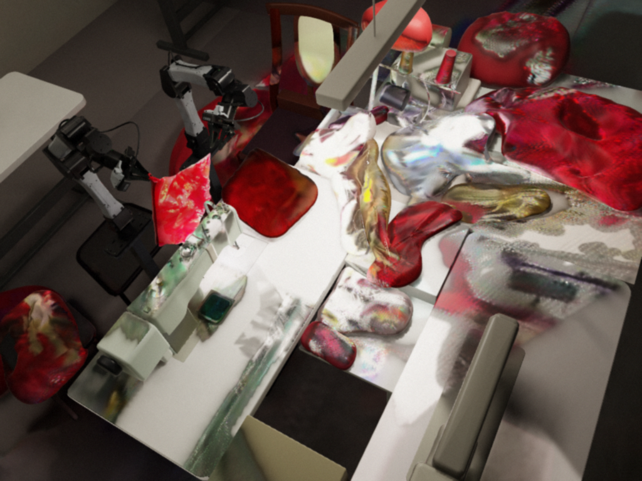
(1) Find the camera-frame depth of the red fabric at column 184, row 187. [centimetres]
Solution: 175
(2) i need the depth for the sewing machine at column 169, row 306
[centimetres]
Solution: 161
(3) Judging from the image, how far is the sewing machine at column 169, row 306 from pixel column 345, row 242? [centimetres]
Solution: 65
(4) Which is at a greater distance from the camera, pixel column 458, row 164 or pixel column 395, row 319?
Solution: pixel column 458, row 164
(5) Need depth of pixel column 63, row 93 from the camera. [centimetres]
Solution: 261
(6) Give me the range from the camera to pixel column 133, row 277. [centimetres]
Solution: 238
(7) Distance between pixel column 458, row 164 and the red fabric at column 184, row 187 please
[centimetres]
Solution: 104
